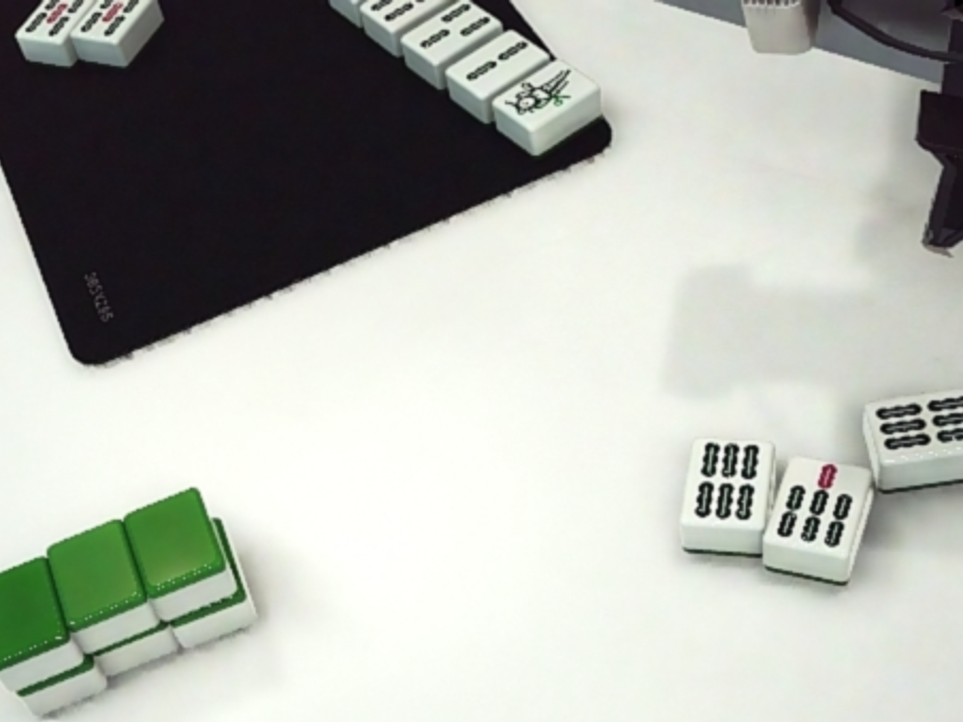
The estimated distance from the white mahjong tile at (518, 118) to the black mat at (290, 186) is twelve centimetres.
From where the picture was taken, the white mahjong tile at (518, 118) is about seventy-nine centimetres away.
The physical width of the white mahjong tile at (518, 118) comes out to five centimetres.
